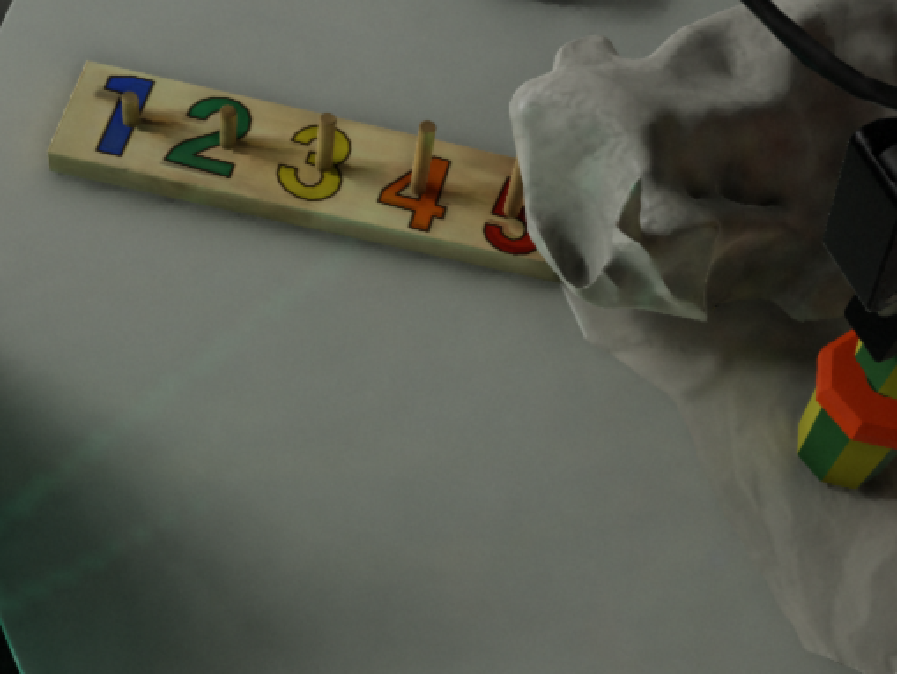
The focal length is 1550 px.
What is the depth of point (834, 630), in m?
0.593
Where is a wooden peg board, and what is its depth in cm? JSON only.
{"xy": [302, 179], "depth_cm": 64.8}
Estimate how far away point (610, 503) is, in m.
0.606
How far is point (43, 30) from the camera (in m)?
0.682
